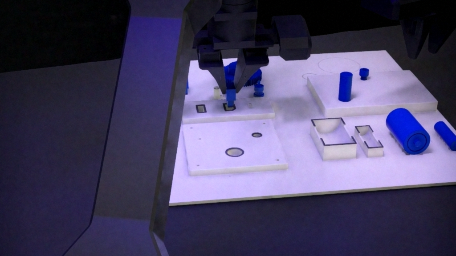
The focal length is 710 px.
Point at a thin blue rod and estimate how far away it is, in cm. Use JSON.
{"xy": [441, 129], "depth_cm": 85.1}
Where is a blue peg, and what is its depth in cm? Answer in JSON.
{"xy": [346, 76], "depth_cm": 89.9}
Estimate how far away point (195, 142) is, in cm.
83.4
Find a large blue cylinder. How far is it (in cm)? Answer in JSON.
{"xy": [402, 128], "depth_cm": 82.2}
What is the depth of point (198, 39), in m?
0.836
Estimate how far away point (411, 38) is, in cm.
85.8
